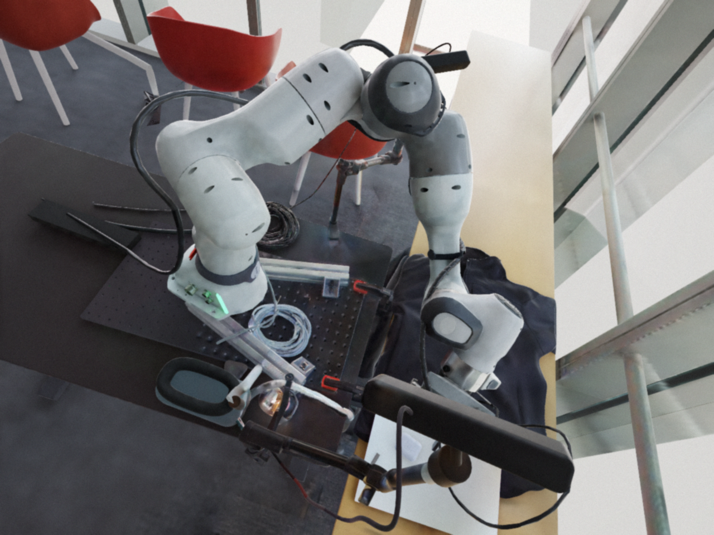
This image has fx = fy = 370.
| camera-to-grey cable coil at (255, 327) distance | 83.9 centimeters |
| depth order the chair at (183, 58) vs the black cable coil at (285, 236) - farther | The chair |
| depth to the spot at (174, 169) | 55.9 centimeters |
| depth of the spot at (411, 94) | 51.6 centimeters |
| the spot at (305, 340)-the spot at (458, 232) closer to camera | The spot at (458, 232) |
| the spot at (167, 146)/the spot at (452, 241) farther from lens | The spot at (452, 241) |
